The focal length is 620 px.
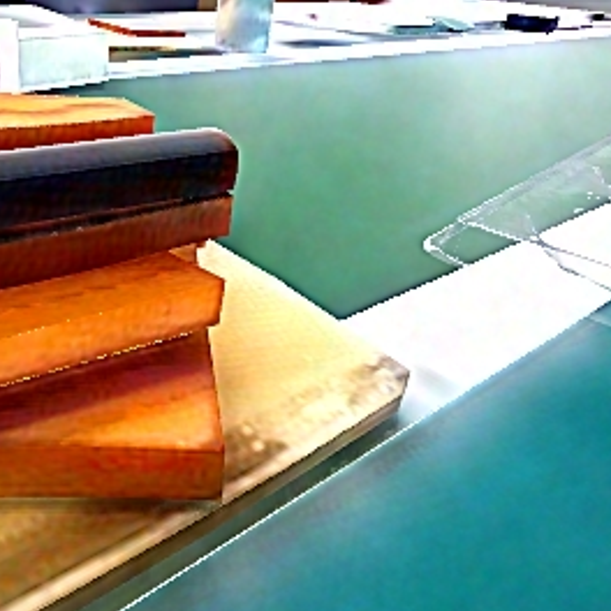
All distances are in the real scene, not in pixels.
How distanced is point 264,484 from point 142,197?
0.243 feet

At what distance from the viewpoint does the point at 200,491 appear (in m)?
0.132

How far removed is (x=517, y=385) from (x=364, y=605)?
3.78 inches

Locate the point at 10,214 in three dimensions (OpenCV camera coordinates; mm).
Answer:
(-68, -21, 130)

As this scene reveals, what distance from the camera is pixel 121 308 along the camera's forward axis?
5.12 inches

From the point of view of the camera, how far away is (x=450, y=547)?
0.151m

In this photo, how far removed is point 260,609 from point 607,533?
0.272 ft

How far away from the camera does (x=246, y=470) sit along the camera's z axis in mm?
148

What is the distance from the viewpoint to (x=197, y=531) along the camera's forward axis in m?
0.135

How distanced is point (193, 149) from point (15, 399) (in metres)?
0.076

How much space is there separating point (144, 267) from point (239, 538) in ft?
0.215

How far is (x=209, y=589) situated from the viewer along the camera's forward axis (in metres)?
0.129

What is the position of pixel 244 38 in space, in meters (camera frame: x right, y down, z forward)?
(-0.075, -0.304, 0.674)

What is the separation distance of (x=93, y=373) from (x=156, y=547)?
0.039m

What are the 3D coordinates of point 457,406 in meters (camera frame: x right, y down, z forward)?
(0.038, 0.026, 0.194)

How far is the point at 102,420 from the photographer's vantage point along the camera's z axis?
0.127 m

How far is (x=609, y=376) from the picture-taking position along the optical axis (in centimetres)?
22.2

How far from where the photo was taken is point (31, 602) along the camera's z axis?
11.0cm
